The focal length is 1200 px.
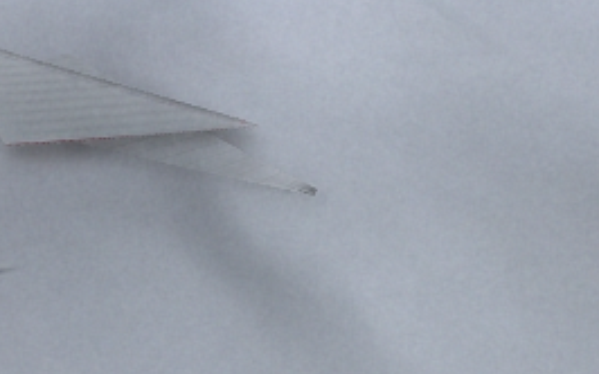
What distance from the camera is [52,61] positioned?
0.445 m

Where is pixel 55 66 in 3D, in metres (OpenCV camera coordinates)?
(-0.088, -0.044, 0.435)

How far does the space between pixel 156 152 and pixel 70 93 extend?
47 mm

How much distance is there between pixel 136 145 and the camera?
39.1cm

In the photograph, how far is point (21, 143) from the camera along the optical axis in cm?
37.4

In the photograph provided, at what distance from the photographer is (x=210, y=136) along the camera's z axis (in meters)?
0.407

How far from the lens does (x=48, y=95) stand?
0.411 m

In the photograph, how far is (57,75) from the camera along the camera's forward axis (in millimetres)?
429

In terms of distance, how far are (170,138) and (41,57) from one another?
78 mm

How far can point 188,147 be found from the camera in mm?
396

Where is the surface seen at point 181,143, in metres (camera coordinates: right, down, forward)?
(-0.039, -0.015, 0.398)

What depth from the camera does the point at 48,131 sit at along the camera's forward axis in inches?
15.16
